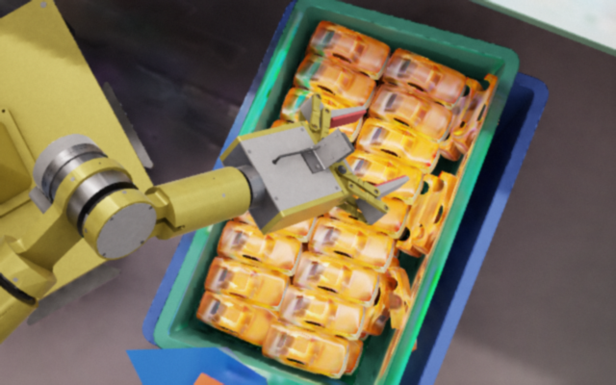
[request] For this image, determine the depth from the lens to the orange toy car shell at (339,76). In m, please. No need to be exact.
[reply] 1.3 metres
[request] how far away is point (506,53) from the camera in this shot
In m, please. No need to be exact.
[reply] 1.2 metres
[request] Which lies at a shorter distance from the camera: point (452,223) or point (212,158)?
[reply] point (452,223)
